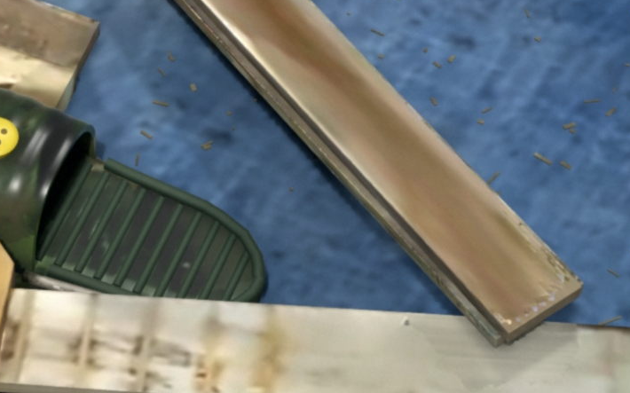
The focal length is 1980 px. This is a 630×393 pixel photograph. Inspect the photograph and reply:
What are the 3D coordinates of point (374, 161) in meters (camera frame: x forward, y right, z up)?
(1.143, 0.035, 0.020)

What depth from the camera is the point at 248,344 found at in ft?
3.553

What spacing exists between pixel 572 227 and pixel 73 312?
343 mm

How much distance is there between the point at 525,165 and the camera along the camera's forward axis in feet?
4.178

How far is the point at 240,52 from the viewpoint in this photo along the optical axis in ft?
3.948

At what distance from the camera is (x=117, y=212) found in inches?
47.17

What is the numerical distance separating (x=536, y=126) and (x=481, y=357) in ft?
0.801

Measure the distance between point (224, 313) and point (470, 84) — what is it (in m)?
0.294

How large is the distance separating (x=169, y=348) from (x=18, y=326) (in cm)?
8.2

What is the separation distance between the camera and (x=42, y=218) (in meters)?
1.191

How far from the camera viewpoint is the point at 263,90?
1190 millimetres

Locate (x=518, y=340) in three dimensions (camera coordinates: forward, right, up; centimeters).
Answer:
(110.1, 11.3, -8.0)

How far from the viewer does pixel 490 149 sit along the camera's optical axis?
1.277 metres

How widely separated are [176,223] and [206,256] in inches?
1.14

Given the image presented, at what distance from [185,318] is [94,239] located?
121mm

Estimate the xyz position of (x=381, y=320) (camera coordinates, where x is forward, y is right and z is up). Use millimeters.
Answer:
(1099, 37, -69)

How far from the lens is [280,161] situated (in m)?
1.257

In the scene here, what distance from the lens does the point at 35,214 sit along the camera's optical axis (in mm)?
1135
